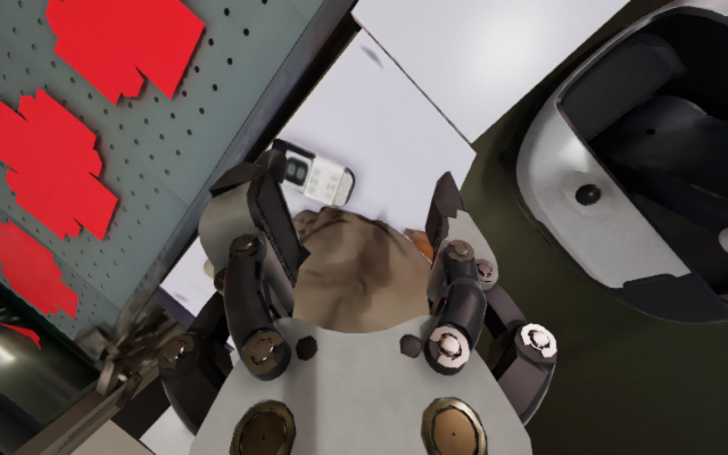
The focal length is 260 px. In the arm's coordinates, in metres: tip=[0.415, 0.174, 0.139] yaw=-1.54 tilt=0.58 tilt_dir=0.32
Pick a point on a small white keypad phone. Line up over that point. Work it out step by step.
Small white keypad phone: pixel (302, 167)
Spot straight below the gripper: (389, 163)
Error right in the picture ~ -0.090 m
Error up in the picture ~ -0.001 m
Picture right, in the arm's axes = (cos(yaw), sin(yaw)) = (cos(-1.54), sin(-1.54)) = (0.031, -1.000)
Picture up, in the arm's axes = (-sin(yaw), cos(yaw)) = (1.000, 0.031)
Move = error right * picture right + error up * picture up = -0.090 * (0.031, -1.000) + (-0.001) * (1.000, 0.031) = (-0.004, 0.090) m
Goal = tip + move = (0.415, 0.174) + (-0.004, 0.090) = (0.411, 0.264) m
Length of the move = sqrt((-0.004)**2 + 0.090**2) = 0.090 m
Lined up before the move (within 0.02 m)? 0.090 >= 0.02, so no
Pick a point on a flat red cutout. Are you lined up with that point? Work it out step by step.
Flat red cutout: pixel (113, 47)
Spot straight below the gripper: (389, 163)
Error right in the picture ~ -0.292 m
Error up in the picture ~ 0.128 m
Picture right, in the arm's axes = (cos(yaw), sin(yaw)) = (cos(-1.54), sin(-1.54)) = (0.031, -1.000)
Picture up, in the arm's axes = (-sin(yaw), cos(yaw)) = (1.000, 0.031)
Move = error right * picture right + error up * picture up = -0.292 * (0.031, -1.000) + 0.128 * (1.000, 0.031) = (0.119, 0.296) m
Goal = tip + move = (0.415, 0.174) + (0.119, 0.296) = (0.534, 0.470) m
Length of the move = sqrt(0.119**2 + 0.296**2) = 0.319 m
Lined up (within 0.02 m)? 0.319 >= 0.02, so no
